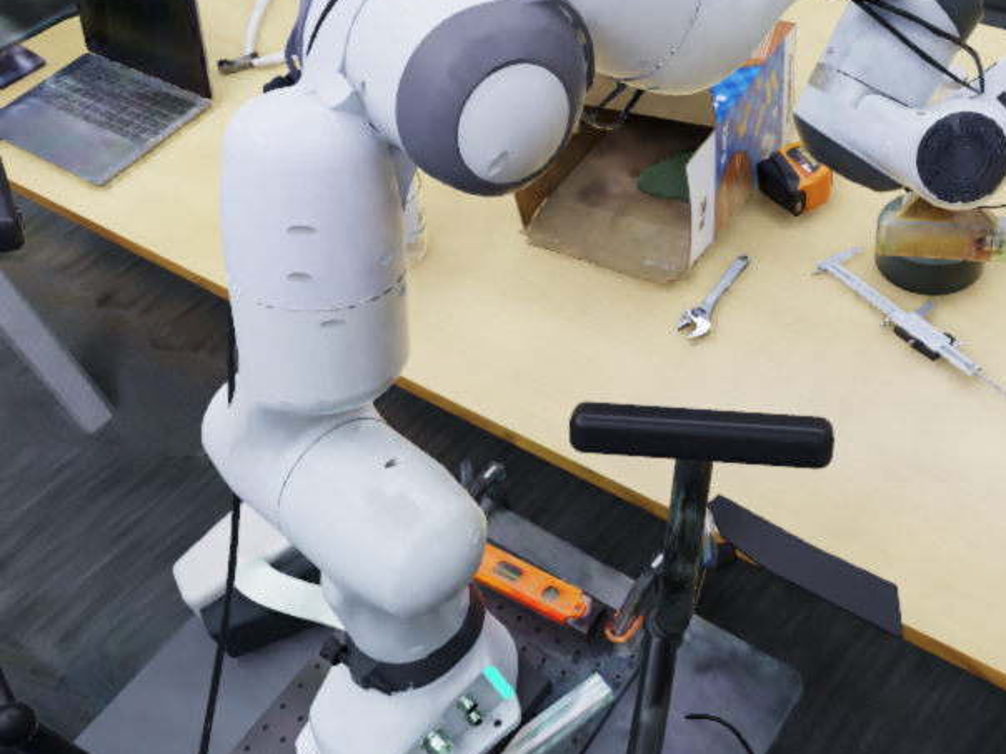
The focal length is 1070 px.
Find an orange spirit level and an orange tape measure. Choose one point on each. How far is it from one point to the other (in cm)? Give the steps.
Orange spirit level: pixel (562, 601), depth ≈ 110.8 cm
Orange tape measure: pixel (801, 178), depth ≈ 129.4 cm
Difference in the image plane ≈ 54.8 cm
Depth difference = 129.4 − 110.8 = 18.6 cm
Distance = √(difference in the image plane² + depth difference²) = √(54.8² + 18.6²) = 57.9 cm
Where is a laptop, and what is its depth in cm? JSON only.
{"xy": [87, 135], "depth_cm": 157.6}
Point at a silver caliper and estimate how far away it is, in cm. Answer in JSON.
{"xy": [928, 342], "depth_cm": 115.6}
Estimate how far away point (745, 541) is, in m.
0.773
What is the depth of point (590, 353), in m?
1.217
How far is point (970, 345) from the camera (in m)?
1.167
